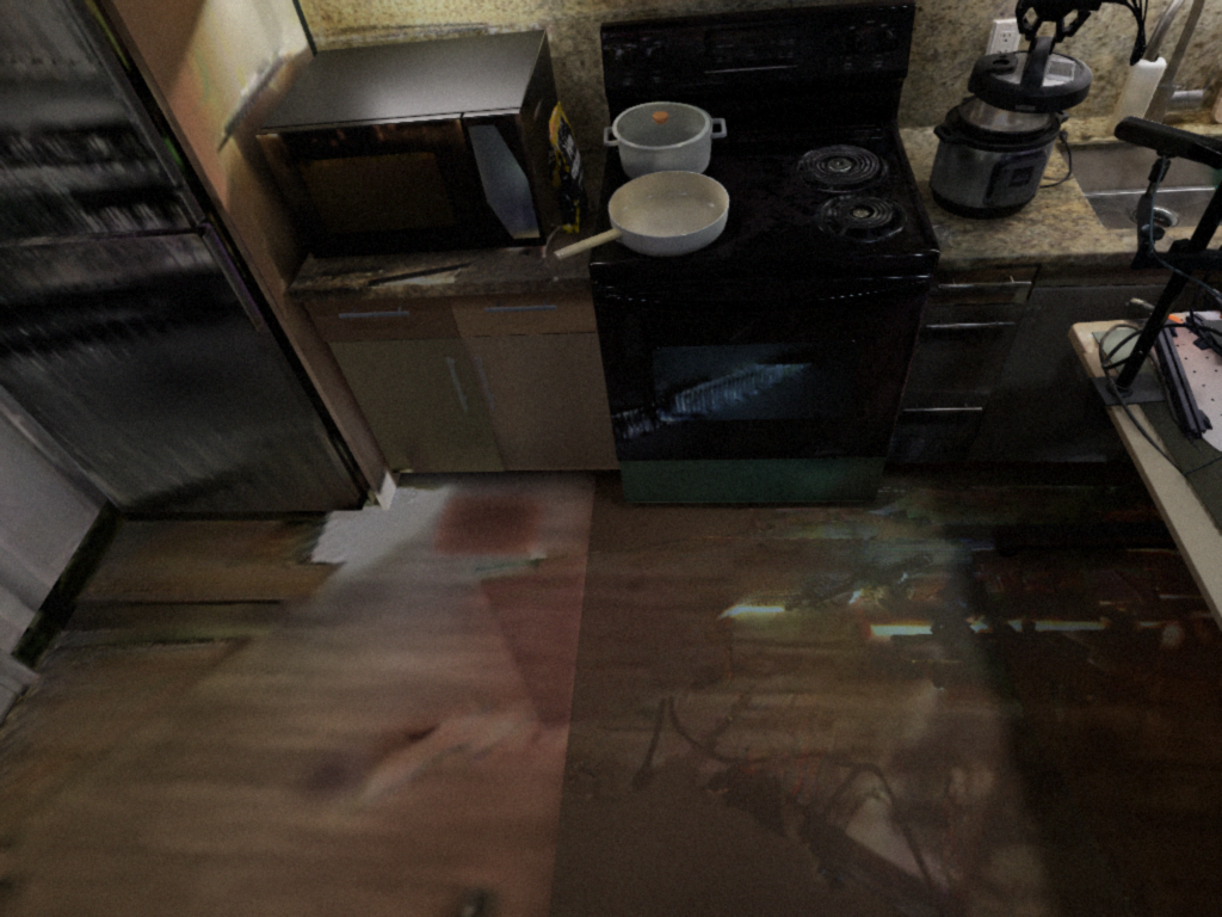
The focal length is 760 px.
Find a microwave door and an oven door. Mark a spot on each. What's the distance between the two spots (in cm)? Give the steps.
Microwave door: at (400, 165), depth ≈ 173.5 cm
Oven door: at (734, 375), depth ≈ 192.1 cm
Difference in the image plane ≈ 91.4 cm
Depth difference = 192.1 - 173.5 = 18.6 cm
Total distance = √(difference in the image plane² + depth difference²) = √(91.4² + 18.6²) = 93.3 cm
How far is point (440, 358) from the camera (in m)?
2.084
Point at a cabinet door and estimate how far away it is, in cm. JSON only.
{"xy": [442, 392], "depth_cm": 218.3}
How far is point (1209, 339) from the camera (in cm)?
154.7
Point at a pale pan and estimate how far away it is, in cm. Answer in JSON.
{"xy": [696, 213], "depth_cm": 180.1}
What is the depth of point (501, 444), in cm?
234.1
